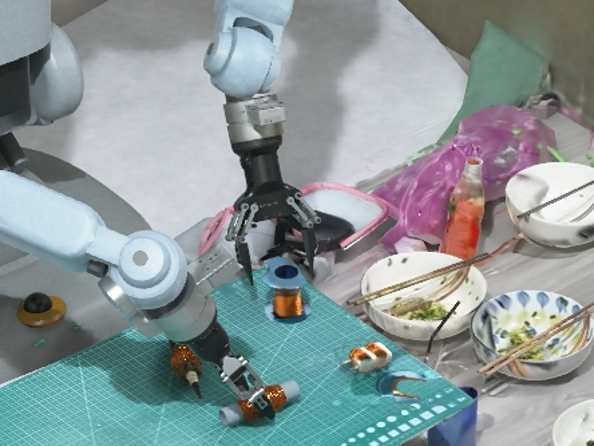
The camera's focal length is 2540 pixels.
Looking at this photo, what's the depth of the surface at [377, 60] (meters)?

4.68 metres

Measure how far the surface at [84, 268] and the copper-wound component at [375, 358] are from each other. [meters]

0.46 metres

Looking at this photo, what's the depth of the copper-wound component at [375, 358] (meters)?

3.37 metres

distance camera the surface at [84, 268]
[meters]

3.11 metres

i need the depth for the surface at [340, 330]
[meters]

3.46 metres

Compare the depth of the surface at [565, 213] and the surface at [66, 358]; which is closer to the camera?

the surface at [66, 358]

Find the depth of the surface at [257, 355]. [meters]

3.41 metres

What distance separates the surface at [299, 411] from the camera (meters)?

3.30 metres

